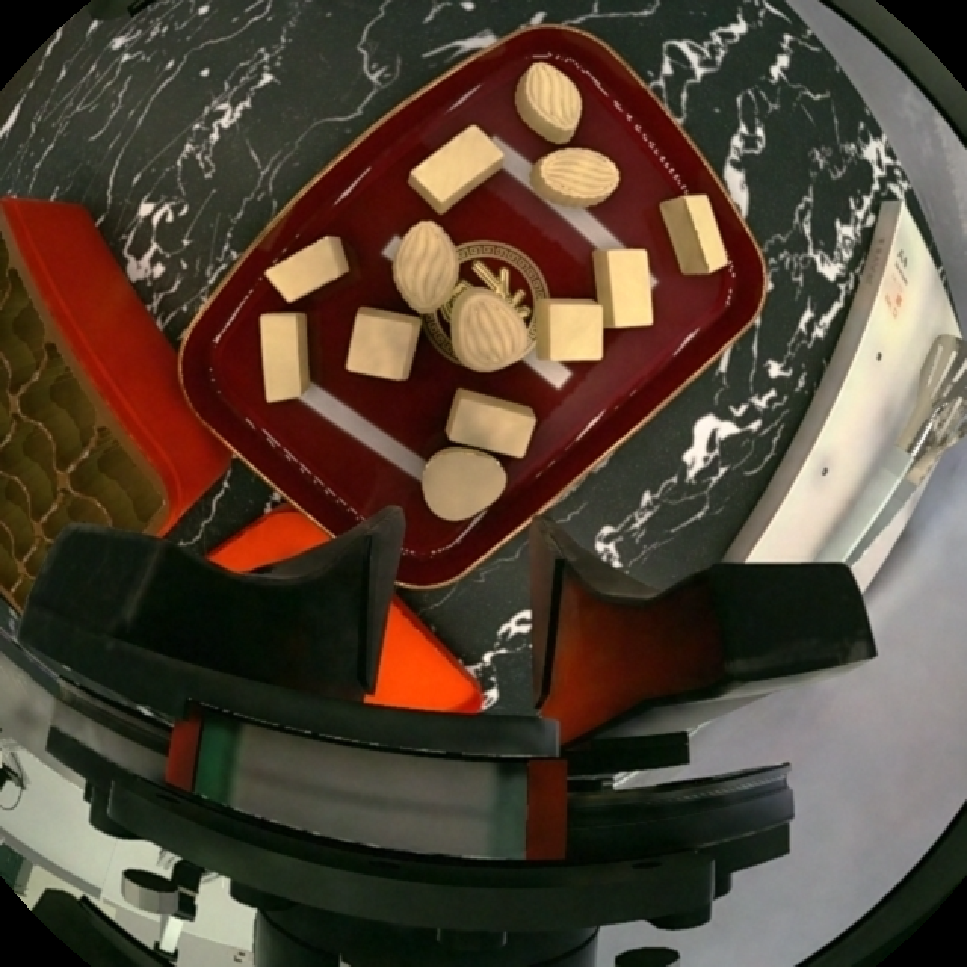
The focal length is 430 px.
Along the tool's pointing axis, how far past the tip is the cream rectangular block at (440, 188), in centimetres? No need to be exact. ~9 cm
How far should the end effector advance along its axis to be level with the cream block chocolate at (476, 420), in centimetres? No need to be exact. ~5 cm
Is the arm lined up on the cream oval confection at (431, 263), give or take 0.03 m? no
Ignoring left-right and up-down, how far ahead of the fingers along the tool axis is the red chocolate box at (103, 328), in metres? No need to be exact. ~0.03 m
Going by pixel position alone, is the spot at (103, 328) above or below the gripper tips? above
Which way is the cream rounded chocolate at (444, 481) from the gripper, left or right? left
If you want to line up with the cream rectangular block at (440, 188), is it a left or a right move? left
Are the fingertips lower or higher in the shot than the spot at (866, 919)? higher
